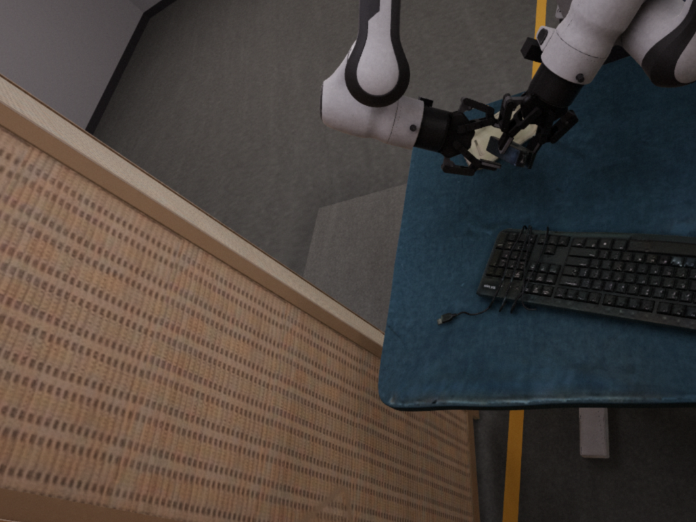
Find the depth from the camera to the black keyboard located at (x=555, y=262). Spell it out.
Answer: one thousand fourteen millimetres
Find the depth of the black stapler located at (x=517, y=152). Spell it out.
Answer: nine hundred sixty-three millimetres
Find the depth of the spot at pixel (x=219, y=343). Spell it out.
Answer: one thousand twenty-three millimetres
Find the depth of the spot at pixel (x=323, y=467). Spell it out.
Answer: one thousand one hundred fifty-two millimetres
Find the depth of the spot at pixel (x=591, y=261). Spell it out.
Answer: nine hundred sixty-nine millimetres
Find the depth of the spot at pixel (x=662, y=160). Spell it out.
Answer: nine hundred ninety-three millimetres
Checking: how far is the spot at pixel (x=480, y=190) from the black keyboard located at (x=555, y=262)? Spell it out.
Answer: two hundred seventy-seven millimetres
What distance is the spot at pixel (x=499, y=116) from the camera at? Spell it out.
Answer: nine hundred fifty millimetres
